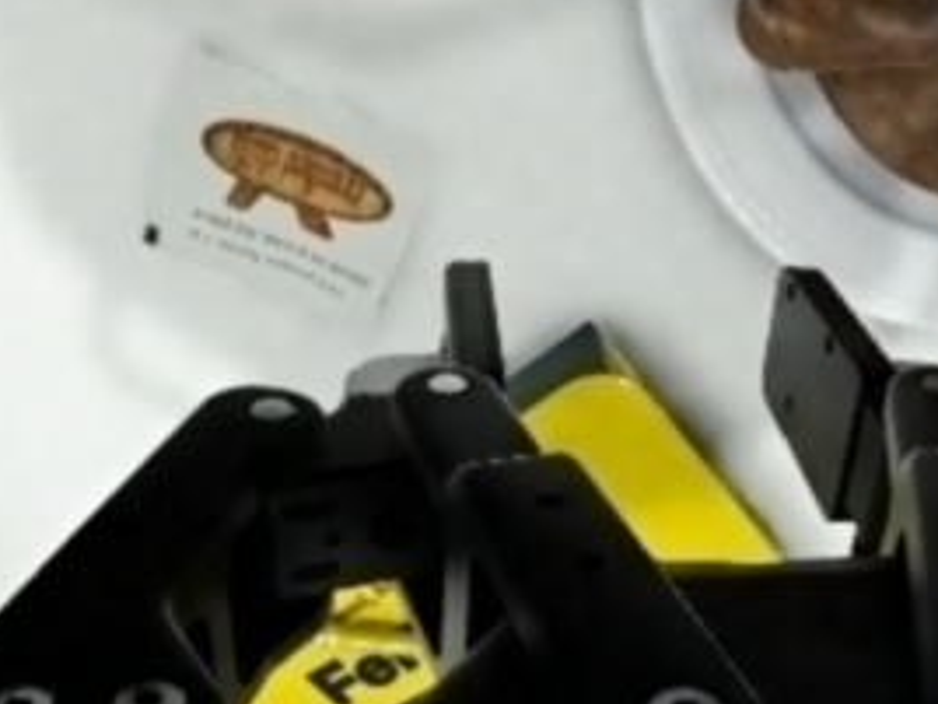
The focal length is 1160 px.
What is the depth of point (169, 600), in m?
0.094
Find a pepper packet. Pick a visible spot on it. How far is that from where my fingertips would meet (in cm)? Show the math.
Where the fingertips would meet: pixel (629, 318), depth ≈ 17.3 cm
Pepper packet: pixel (348, 222), depth ≈ 27.5 cm
Forward = object depth − fingertip depth = 27.5 − 17.3 = 10.2 cm
Right of the fingertips ≈ -4.9 cm
Down from the fingertips ≈ -2.3 cm
Distance = √(forward² + right² + down²) = √(10.2² + (-4.9)² + (-2.3)²) = 11.5 cm
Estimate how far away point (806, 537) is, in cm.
31.5
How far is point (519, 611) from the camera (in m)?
0.089
